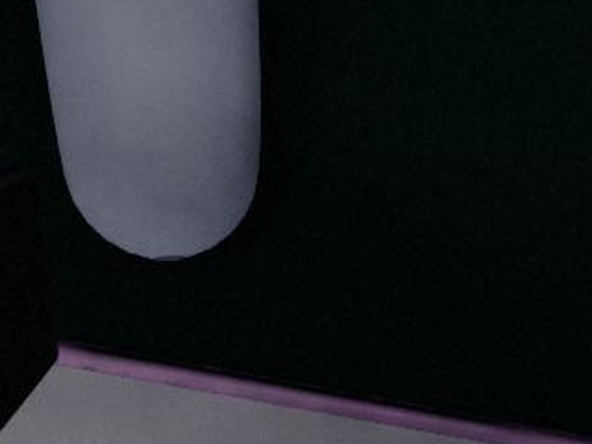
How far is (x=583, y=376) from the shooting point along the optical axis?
0.18 meters

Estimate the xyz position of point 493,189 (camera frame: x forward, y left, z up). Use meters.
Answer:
(0.186, -0.052, 0.009)

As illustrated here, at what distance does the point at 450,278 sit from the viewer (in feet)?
0.60

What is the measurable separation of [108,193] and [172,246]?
1.8cm

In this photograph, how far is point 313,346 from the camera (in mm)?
180

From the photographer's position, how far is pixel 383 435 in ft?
0.56

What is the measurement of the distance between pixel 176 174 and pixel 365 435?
7.6cm

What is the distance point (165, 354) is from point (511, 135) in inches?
4.14

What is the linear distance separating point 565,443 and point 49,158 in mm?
146

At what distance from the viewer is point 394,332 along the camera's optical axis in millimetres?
181

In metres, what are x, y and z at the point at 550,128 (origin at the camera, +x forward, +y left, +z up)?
(0.189, -0.069, 0.025)

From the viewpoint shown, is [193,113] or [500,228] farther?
[500,228]

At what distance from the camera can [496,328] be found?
0.18 meters

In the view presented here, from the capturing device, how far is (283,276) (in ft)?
0.60

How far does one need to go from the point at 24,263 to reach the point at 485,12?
147 mm

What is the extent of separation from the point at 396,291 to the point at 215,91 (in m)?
0.07

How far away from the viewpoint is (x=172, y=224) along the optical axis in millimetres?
154

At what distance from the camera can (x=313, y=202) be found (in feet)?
0.60

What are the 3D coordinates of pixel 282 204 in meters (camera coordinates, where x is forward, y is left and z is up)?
(0.184, 0.003, 0.004)
